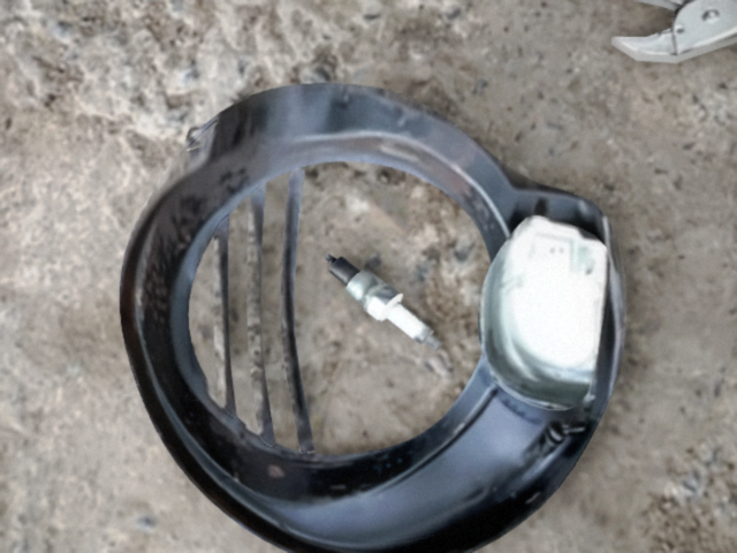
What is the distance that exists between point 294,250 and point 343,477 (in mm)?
135

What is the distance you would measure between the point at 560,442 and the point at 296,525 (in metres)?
0.152

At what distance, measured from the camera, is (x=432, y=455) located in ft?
2.327

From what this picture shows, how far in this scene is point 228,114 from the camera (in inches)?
28.33

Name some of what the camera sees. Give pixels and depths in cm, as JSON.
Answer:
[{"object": "black cover", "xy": [390, 512], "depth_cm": 70.8}, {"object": "whitish oval cover", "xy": [556, 278], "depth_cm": 71.4}, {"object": "spark plug", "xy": [379, 301], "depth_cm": 73.2}]

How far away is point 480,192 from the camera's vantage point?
73.3 centimetres

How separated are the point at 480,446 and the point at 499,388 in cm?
3.3

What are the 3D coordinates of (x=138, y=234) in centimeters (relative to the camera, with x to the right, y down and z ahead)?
(-12.8, -2.3, 71.3)

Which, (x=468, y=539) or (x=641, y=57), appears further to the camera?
(x=641, y=57)

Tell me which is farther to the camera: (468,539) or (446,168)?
(446,168)

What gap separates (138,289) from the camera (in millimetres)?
720

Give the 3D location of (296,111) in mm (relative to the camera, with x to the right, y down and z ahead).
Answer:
(-41, -95, 737)

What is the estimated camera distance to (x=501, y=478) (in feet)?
2.314

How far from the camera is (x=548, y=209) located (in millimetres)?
726

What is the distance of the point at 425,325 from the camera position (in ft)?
2.401

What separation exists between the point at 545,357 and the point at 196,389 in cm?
20.0

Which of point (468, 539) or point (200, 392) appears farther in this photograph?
point (200, 392)

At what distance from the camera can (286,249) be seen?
0.750 metres
